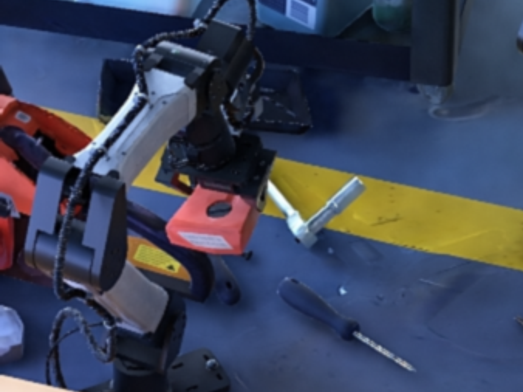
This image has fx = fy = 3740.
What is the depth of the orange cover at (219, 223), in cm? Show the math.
Physical span ≈ 8.7 cm
Edge pixels: (178, 212), (251, 232)
Span in the image = √((251 - 178)² + (232 - 212)²) = 76 px
Depth = focal length × physical span / span in the image = 3740 × 8.7 / 76 = 428.1 cm
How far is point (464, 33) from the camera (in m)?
4.692
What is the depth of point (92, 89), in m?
4.670
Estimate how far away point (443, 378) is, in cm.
430.5
